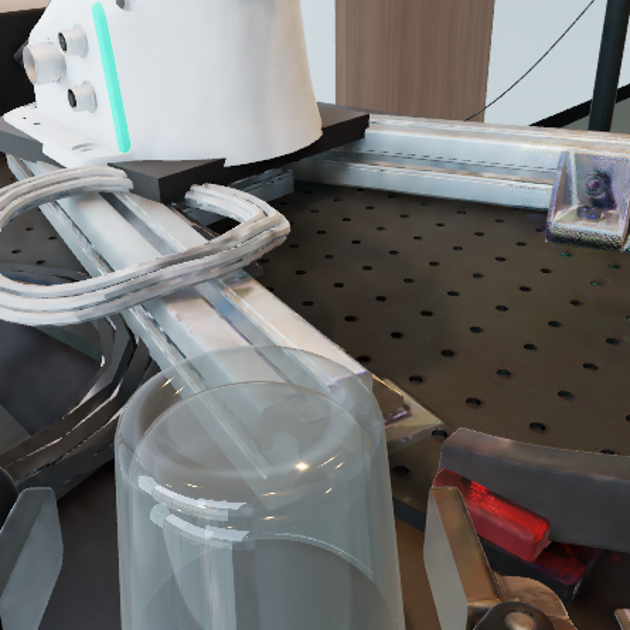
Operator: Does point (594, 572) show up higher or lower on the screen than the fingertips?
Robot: lower
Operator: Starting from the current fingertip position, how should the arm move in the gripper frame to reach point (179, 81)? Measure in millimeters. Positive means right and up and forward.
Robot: -42, 77, 243
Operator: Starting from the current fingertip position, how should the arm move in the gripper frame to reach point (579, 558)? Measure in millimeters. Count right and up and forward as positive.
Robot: 96, -37, 16
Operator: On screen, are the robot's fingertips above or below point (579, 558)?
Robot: above
